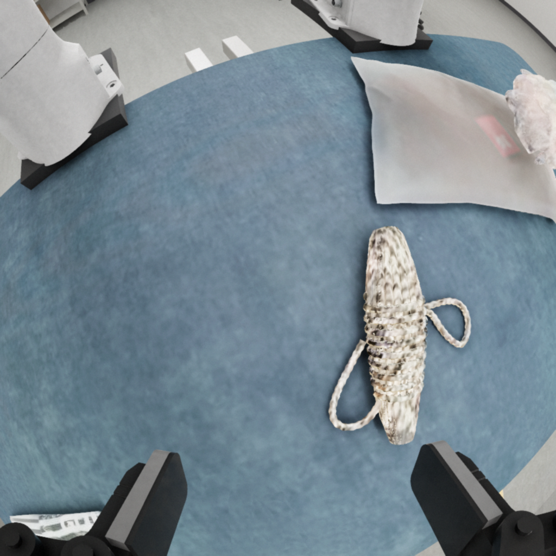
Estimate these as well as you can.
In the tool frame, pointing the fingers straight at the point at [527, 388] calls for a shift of 30.7 cm to the right and 9.6 cm down.
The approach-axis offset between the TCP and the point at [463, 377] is 15.4 cm.
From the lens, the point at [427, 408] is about 22.8 cm away.
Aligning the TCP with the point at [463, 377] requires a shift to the right.
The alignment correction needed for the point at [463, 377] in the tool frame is 18.8 cm to the right and 6.2 cm down.
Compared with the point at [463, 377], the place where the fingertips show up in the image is lower.
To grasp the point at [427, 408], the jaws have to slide right.
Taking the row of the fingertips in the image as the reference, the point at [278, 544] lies below it.
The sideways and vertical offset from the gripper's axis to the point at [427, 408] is 14.2 cm to the right and 8.7 cm down.
